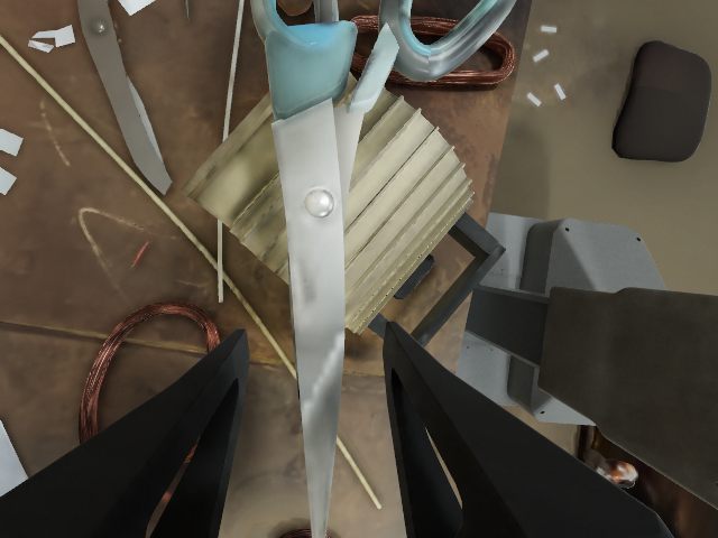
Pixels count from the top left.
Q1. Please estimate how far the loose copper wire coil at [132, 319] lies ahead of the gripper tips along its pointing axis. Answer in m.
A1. 0.134

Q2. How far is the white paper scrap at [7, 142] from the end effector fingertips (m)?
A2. 0.317

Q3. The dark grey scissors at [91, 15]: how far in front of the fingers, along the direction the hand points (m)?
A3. 0.253

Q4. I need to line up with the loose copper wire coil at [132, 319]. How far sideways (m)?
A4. 0.152 to the left

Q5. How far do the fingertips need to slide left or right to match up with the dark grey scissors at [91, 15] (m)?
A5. 0.168 to the left

